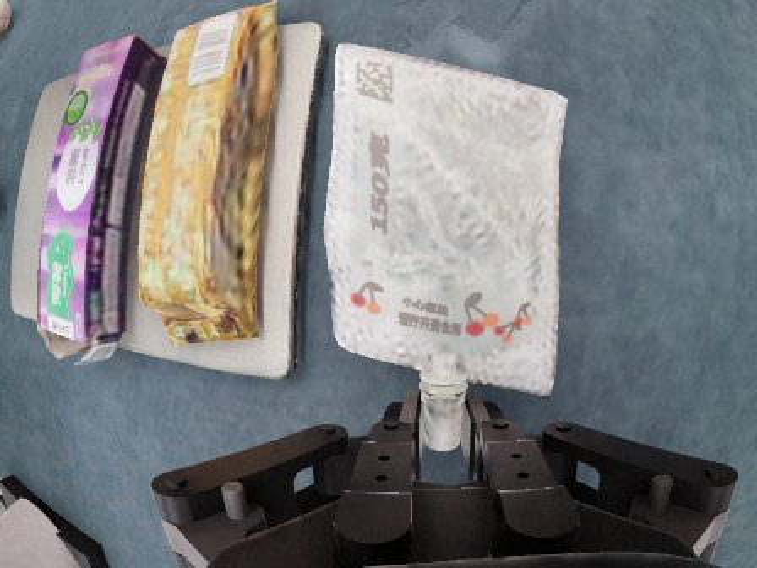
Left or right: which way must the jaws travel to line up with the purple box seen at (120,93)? Left.
